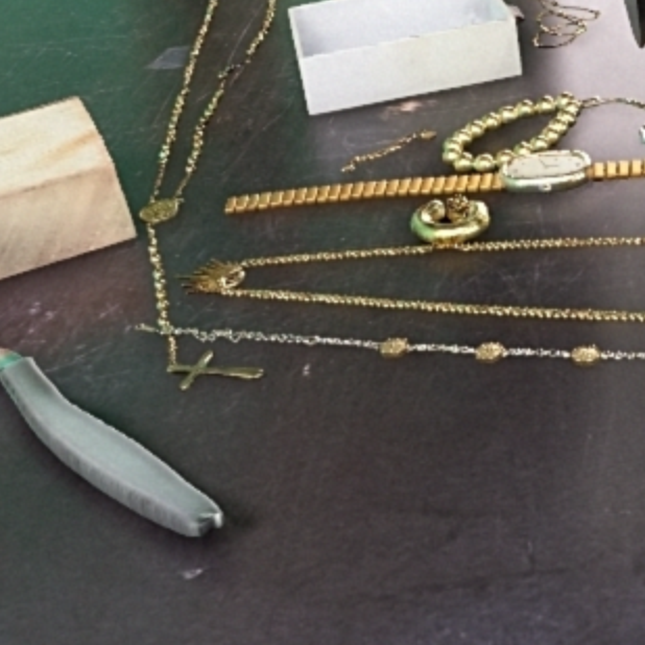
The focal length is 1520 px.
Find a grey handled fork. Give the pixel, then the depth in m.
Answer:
(94, 462), 0.397 m

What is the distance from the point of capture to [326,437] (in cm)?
40.0

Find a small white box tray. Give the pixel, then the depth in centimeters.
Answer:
[353,59], 57.6 centimeters

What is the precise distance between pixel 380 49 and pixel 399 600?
285 mm

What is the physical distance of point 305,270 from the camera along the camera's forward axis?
0.481m

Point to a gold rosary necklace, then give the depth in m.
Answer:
(159,207), 0.536 m

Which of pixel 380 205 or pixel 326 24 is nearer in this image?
pixel 380 205

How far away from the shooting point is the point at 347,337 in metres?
0.441

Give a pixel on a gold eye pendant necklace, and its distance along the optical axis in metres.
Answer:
[216, 282], 0.481 metres

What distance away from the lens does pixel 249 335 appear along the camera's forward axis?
448 mm

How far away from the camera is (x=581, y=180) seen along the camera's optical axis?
1.610ft

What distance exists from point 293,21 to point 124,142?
0.085 meters

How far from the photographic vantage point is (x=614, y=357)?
405 mm

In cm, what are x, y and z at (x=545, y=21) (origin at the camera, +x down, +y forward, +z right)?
(-12.6, 63.1, 9.4)

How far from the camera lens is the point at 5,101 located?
0.666 m

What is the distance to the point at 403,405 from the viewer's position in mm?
406

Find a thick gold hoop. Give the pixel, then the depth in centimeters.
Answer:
(428, 230), 47.5 centimeters

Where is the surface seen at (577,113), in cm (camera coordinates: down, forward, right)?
(-7.4, 53.7, 9.1)

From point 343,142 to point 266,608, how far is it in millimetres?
250

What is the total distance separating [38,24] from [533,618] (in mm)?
511
